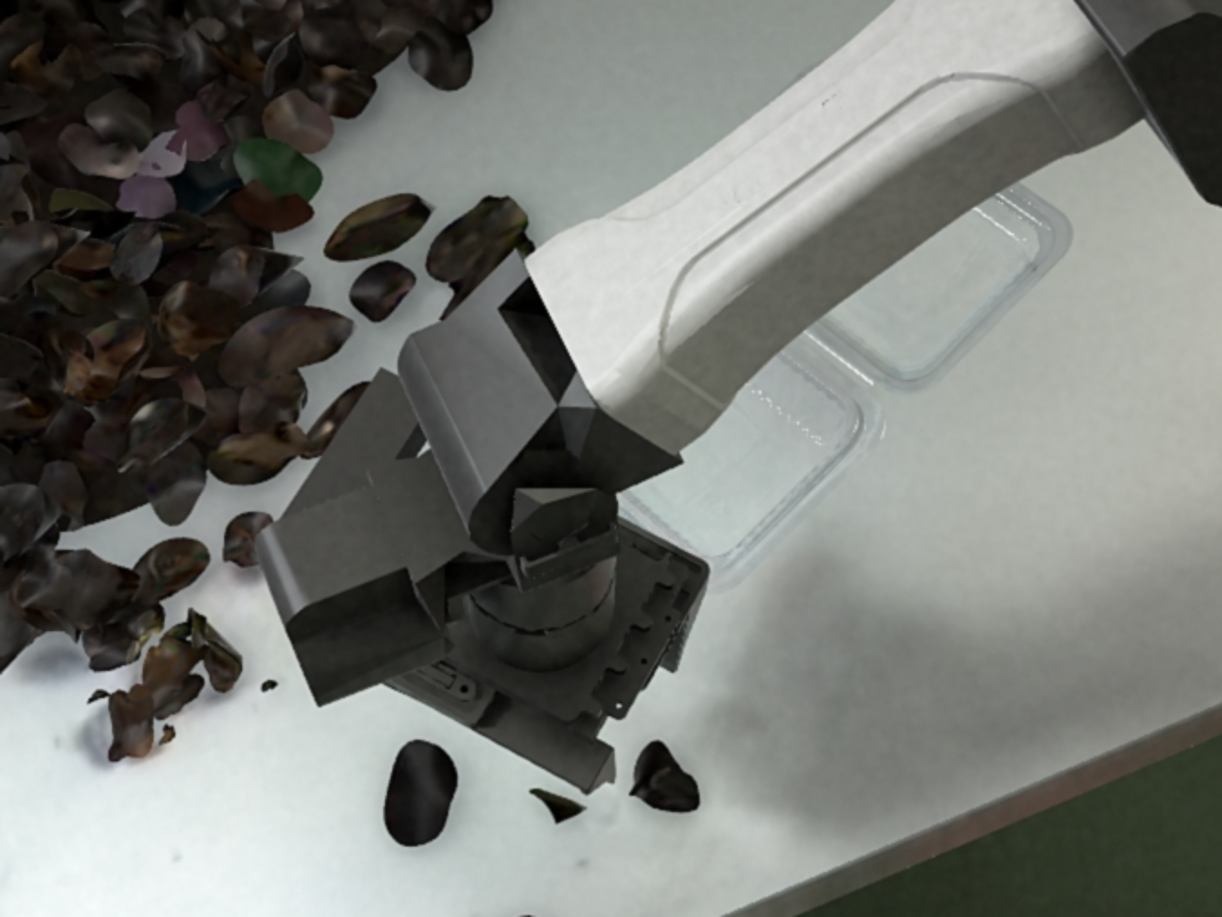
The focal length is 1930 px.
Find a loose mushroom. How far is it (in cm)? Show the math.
Location: (664, 791)
Endpoints: (636, 764), (699, 795)
Size in the image = sqrt((699 - 636)**2 + (795 - 764)**2) = 70 px
True size ~ 3.4 cm
Distance = focal length * true size / size in the image = 1930 * 3.4 / 70 = 93.7 cm
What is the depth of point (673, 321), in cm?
57.4
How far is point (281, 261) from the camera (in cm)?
101.4
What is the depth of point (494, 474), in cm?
58.6
